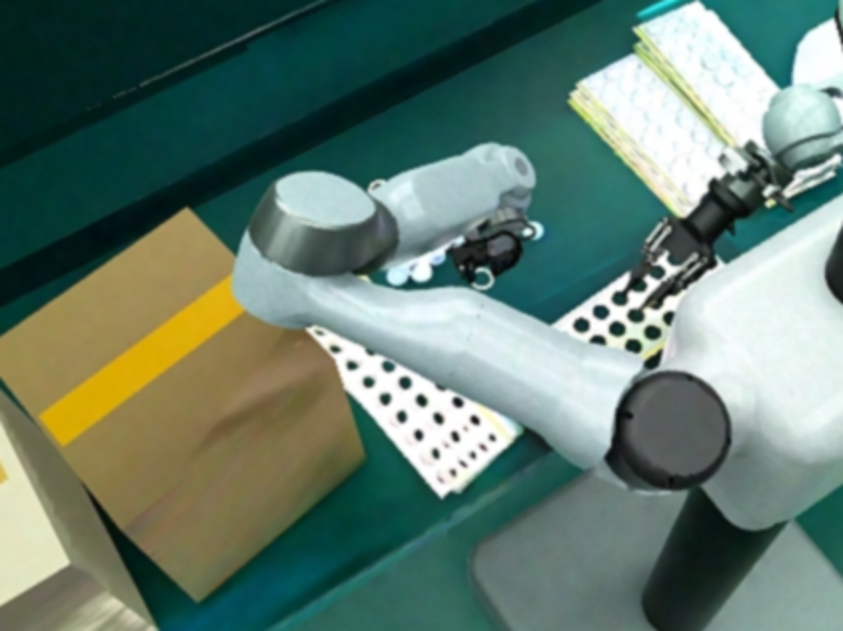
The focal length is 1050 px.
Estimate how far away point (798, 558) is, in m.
1.924
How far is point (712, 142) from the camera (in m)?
1.600
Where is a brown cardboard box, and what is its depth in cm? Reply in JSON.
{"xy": [182, 468], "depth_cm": 106.9}
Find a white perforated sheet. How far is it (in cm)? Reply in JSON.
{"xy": [352, 384], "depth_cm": 143.5}
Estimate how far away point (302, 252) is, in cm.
84.0
